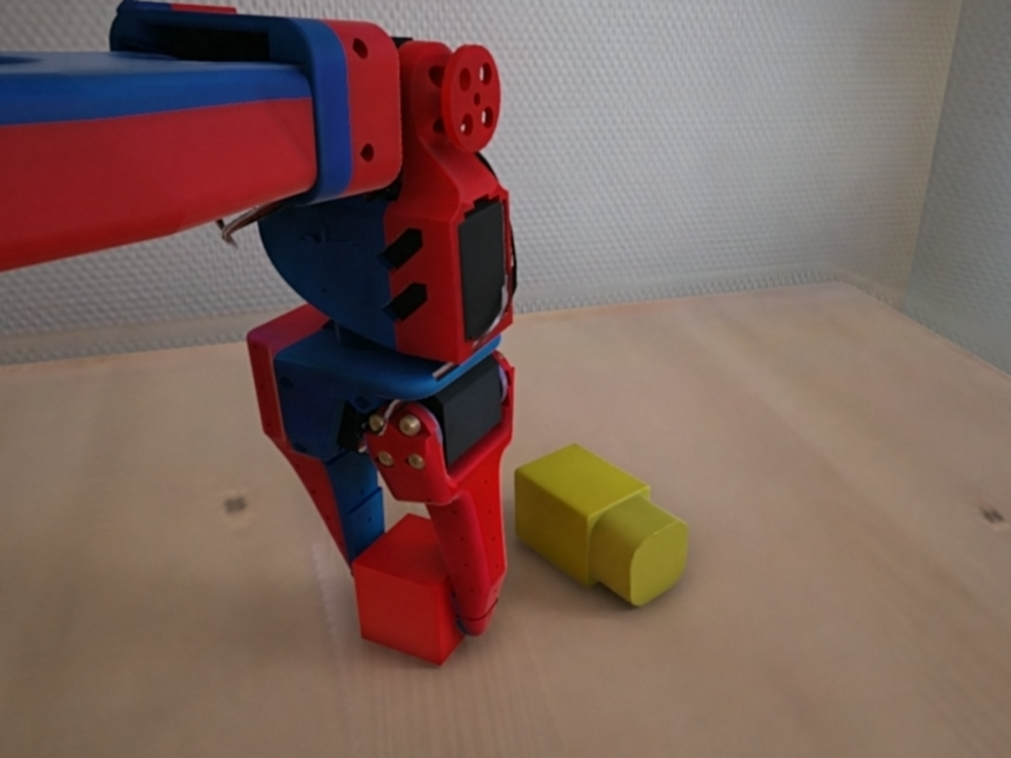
- How wide do my fingers need to spread to hold the hollow yellow block at (609, 545), in millimeters? Digits only.
= 42
- Estimate the physical length of the hollow yellow block at (609, 545) from the picture. Give it in millimeters. Digits only.
= 69
- dist the hollow yellow block at (609, 545) to the red cube at (398, 612), in millimeters? Digits only.
= 71
